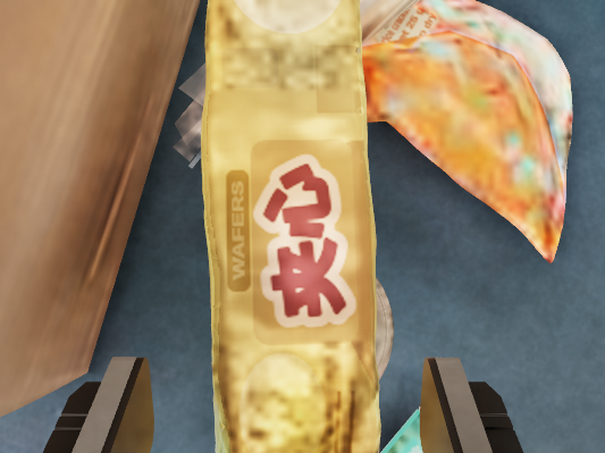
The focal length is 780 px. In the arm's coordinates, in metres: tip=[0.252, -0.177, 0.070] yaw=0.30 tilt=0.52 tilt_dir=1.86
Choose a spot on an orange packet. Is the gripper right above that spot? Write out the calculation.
Orange packet: at (514, 135)
Spot straight below the gripper: (288, 384)
Offset right in the image ≈ 0.075 m
Offset up in the image ≈ 0.078 m
Image right, in the arm's axes = (cos(yaw), sin(yaw)) = (cos(0.30), sin(0.30)) = (0.955, 0.296)
Image up, in the arm's axes = (-sin(yaw), cos(yaw)) = (-0.296, 0.955)
Move = offset right × image right + offset up × image up = 0.075 × (0.955, 0.296) + 0.078 × (-0.296, 0.955) = (0.049, 0.097) m
Goal = tip + move = (0.252, -0.177) + (0.049, 0.097) = (0.301, -0.080) m
Length of the move = √(0.049² + 0.097²) = 0.109 m
Lined up (within 0.02 m)? 0.109 ≥ 0.02, so no
